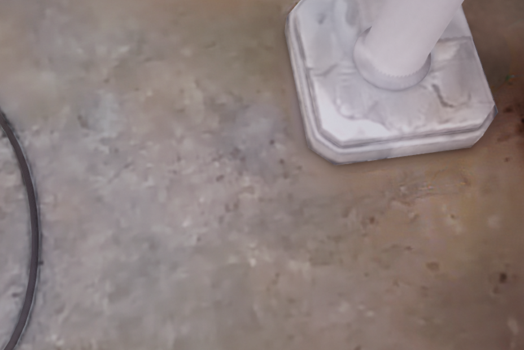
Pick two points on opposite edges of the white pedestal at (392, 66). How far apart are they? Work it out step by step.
Real span ≈ 32.4 cm
Edges: (294, 79), (478, 55)
Span in the image = √((478 - 294)² + (79 - 55)²) = 186 px
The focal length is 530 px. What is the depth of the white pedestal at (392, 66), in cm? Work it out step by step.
Distance = focal length · real span / span in the image = 530 · 32.4 / 186 = 92.3 cm
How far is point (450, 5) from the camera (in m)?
0.710
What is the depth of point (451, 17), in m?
0.754
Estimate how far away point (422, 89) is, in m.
0.899
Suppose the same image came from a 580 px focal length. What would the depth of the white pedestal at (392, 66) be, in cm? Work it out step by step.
Distance = focal length · real span / span in the image = 580 · 32.4 / 186 = 101.0 cm
